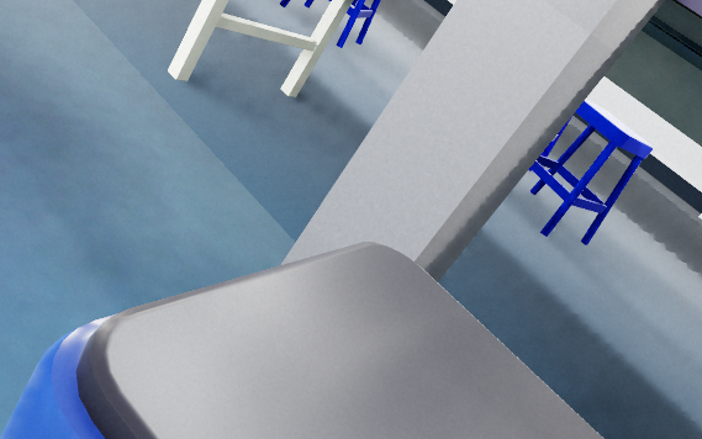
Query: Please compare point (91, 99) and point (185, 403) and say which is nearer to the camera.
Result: point (185, 403)
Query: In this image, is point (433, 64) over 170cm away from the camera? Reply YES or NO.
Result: NO
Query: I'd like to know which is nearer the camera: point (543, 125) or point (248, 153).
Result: point (543, 125)
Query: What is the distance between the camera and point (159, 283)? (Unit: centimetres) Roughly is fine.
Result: 102cm
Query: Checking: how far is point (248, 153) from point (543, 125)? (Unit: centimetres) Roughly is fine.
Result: 95cm
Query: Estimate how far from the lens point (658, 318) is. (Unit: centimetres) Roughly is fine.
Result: 234cm
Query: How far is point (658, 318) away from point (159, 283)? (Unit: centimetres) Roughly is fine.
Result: 194cm
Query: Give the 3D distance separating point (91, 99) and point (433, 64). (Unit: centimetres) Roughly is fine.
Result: 89cm
